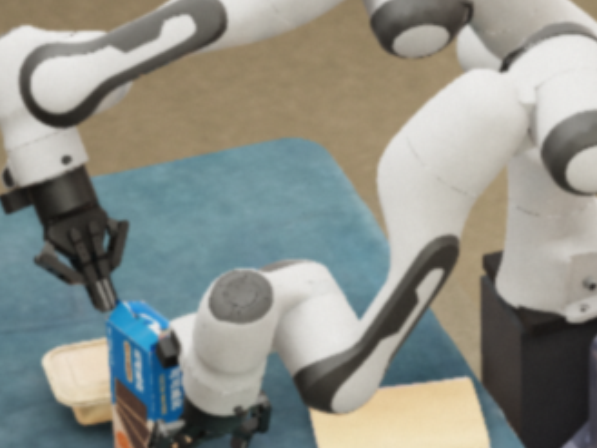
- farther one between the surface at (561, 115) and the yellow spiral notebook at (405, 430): The yellow spiral notebook at (405, 430)
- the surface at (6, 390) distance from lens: 4.6 m
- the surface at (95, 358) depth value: 4.5 m
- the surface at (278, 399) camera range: 4.5 m
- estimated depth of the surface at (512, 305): 4.7 m
